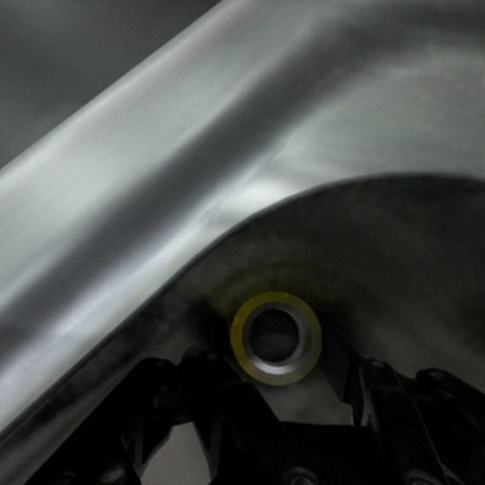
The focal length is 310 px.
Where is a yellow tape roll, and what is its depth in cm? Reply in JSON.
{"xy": [295, 363], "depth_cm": 15.2}
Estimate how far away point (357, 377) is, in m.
0.12
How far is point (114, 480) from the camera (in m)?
0.07
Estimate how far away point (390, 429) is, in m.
0.08
